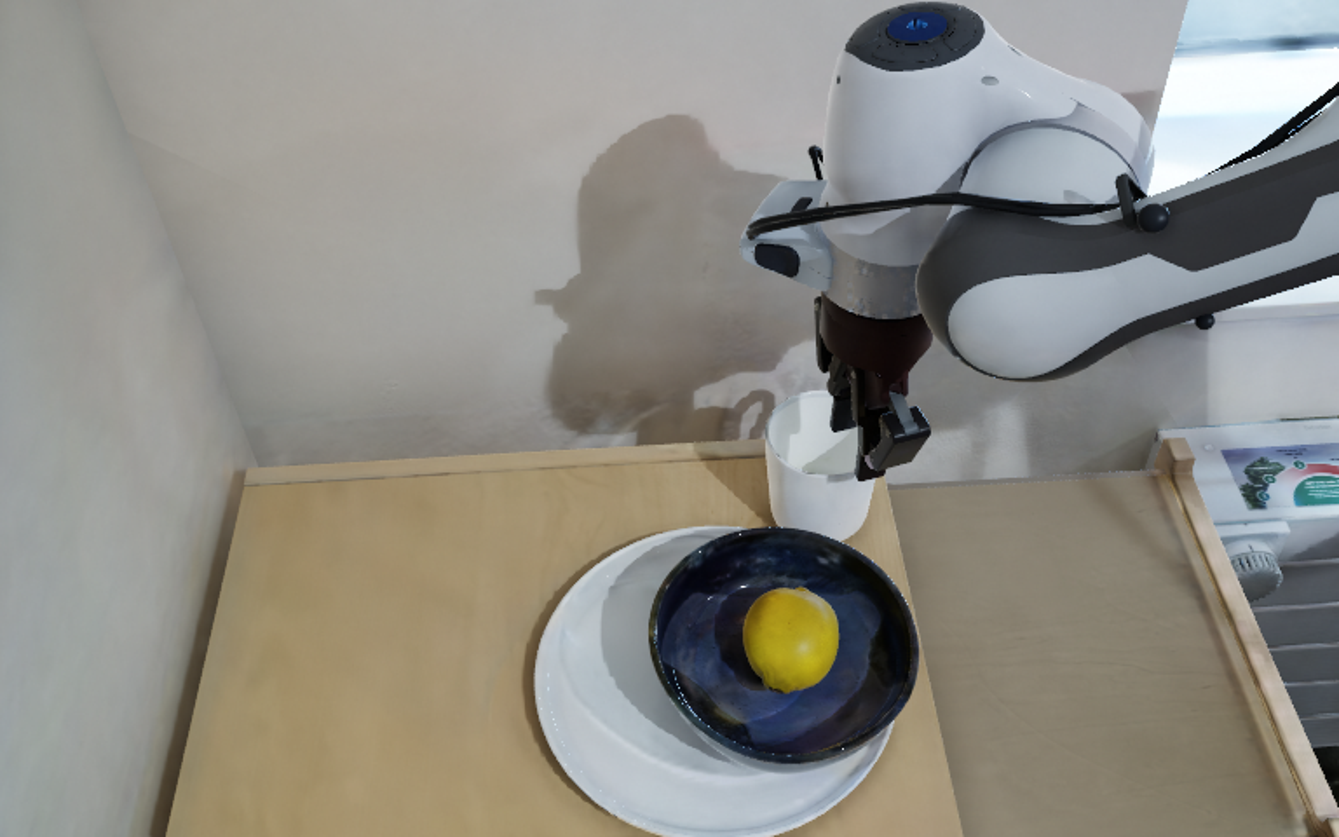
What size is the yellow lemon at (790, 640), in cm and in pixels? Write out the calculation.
True size ~ 7.1 cm
Edges: (790, 589), (790, 692)
Size in pixels = 692 - 589 = 103 px
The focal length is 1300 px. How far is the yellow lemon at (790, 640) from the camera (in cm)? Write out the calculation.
Distance from the camera = focal length * true size / size in pixels = 1300 * 7.1 / 103 = 89.6 cm
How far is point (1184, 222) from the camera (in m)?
0.577
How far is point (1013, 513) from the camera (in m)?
1.116
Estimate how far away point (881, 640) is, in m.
0.942
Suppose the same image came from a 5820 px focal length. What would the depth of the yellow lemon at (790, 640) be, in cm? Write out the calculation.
Distance from the camera = focal length * true size / size in pixels = 5820 * 7.1 / 103 = 401.2 cm
